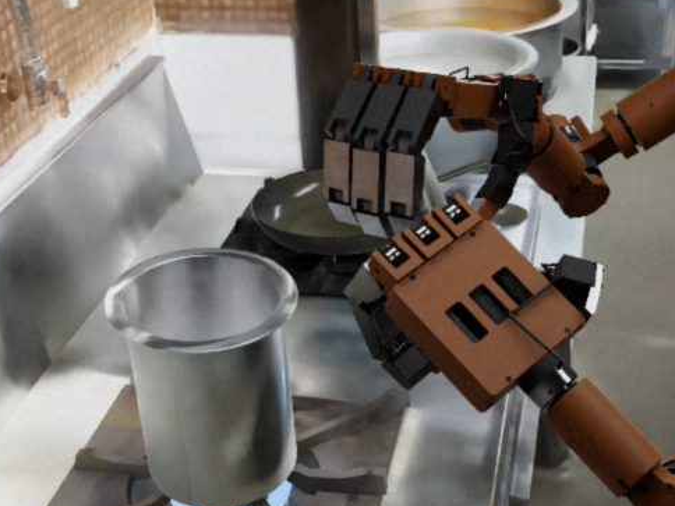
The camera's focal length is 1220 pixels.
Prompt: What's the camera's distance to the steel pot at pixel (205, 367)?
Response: ~4.0 feet

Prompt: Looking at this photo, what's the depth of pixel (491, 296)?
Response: ~3.5 feet

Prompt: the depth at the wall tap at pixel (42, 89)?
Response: ~5.4 feet

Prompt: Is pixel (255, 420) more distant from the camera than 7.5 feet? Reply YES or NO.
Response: NO

